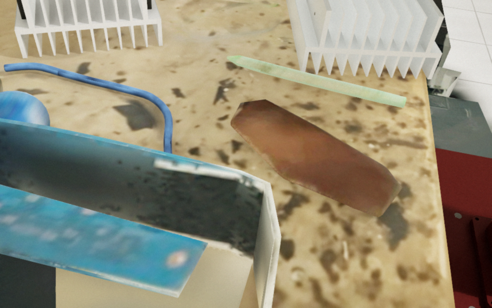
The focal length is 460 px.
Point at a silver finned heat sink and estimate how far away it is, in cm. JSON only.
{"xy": [403, 34], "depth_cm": 32.7}
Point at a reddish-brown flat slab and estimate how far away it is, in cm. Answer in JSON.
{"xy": [318, 149], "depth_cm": 27.9}
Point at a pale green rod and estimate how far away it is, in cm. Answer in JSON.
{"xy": [250, 63], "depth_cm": 33.8}
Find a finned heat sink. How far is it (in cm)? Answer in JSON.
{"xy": [29, 18], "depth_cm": 31.5}
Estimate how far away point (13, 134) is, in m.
0.206
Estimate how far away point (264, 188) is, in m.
0.190
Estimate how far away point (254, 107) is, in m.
0.304
